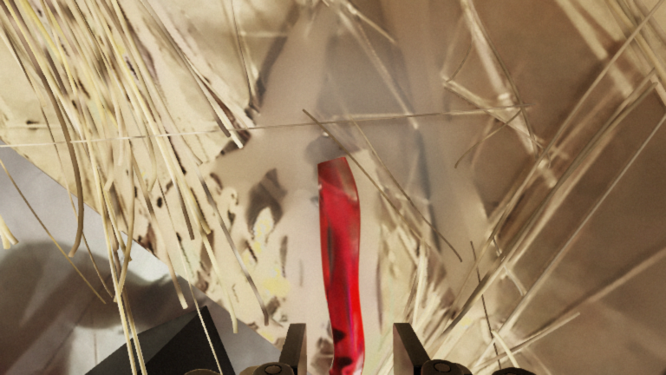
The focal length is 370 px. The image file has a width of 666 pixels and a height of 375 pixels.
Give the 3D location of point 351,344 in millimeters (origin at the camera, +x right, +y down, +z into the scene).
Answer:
(11, 89, 209)

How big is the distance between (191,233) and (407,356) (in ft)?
0.48

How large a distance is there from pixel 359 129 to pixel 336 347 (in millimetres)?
128

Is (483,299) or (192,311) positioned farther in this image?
(192,311)

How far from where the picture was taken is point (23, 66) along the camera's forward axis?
218 millimetres

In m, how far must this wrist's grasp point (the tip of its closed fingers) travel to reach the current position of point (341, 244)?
0.06

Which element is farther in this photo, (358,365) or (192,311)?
(192,311)

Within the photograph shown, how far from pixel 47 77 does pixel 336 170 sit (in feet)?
0.59

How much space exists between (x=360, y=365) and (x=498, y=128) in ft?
0.53

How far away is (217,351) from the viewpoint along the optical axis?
0.60 metres

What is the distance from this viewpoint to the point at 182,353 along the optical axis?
50.6cm

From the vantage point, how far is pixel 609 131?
216 mm

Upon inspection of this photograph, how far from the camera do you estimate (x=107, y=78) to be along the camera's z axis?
21.7cm

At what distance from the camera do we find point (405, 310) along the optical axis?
218mm

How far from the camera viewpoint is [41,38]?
0.21 metres

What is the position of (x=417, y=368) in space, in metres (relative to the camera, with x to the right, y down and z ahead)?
(0.027, 0.057, 0.115)

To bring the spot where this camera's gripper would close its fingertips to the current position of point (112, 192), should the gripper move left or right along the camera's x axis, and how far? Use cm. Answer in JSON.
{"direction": "left", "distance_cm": 13.6}

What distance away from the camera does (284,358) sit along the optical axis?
12.1 cm

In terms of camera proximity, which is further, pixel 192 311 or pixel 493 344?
pixel 192 311

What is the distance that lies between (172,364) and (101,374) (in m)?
0.08

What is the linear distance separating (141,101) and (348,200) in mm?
136

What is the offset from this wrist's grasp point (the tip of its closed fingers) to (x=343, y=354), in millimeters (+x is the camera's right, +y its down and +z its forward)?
(-1, 30, 56)

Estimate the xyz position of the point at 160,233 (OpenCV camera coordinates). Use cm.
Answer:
(-10.2, 2.8, 21.8)

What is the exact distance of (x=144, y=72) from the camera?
8.47 inches

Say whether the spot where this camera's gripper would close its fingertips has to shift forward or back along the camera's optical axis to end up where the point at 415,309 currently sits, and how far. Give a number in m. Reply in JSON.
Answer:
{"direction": "forward", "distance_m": 0.063}
